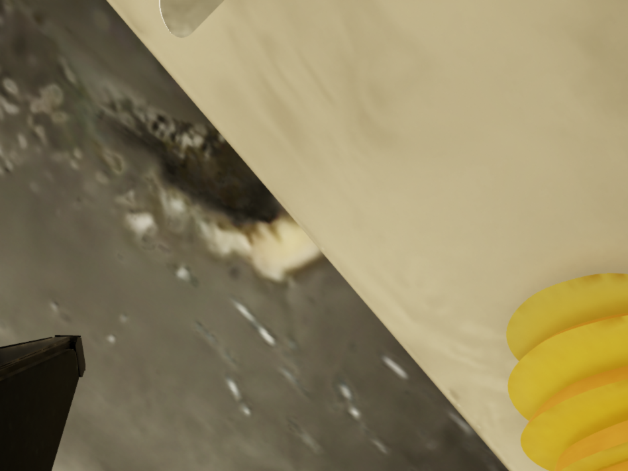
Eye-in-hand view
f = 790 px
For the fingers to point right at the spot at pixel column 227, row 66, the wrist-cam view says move up.
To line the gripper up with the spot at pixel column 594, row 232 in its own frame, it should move 6 cm to the right and 3 cm down.
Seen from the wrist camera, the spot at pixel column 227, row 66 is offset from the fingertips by 4 cm to the left.
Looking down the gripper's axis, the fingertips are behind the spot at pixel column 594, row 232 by 10 cm.
